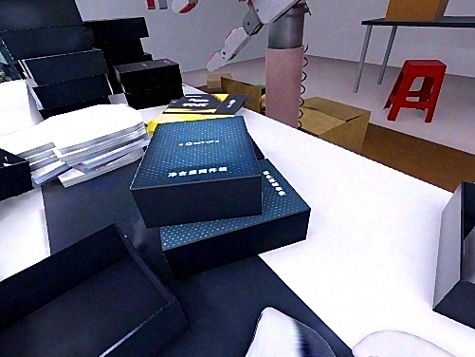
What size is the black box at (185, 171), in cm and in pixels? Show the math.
Actual size ≈ 12.7 cm
Opposite edges: (134, 178), (258, 163)
Size in pixels = √((258 - 134)² + (178 - 163)²) = 125 px
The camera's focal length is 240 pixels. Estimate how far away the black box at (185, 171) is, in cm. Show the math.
Distance from the camera = focal length · actual size / size in pixels = 240 · 12.7 / 125 = 24.4 cm
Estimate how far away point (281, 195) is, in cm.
30.0
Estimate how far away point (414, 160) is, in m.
1.854
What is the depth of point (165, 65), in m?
0.700
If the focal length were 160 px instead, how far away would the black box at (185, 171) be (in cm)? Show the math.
Distance from the camera = focal length · actual size / size in pixels = 160 · 12.7 / 125 = 16.3 cm
